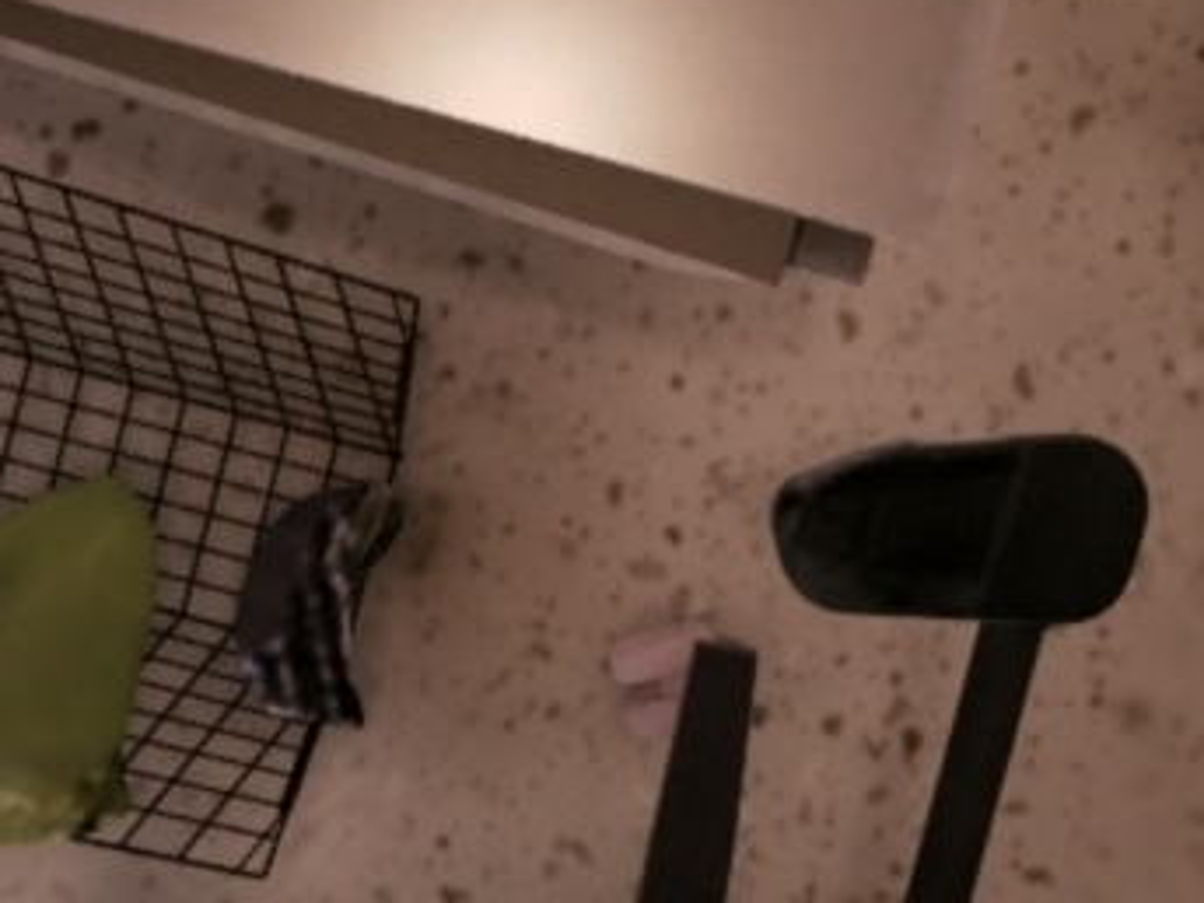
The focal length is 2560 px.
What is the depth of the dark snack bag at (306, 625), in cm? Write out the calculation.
Real size: about 12.5 cm
Endpoints: (288, 717), (335, 486)
Size in pixels = sqrt((335 - 288)^2 + (717 - 486)^2) = 236 px
Distance from the camera = focal length * real size / size in pixels = 2560 * 12.5 / 236 = 135.6 cm
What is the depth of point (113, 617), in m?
1.368
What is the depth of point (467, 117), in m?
0.533
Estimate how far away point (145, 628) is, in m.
1.372
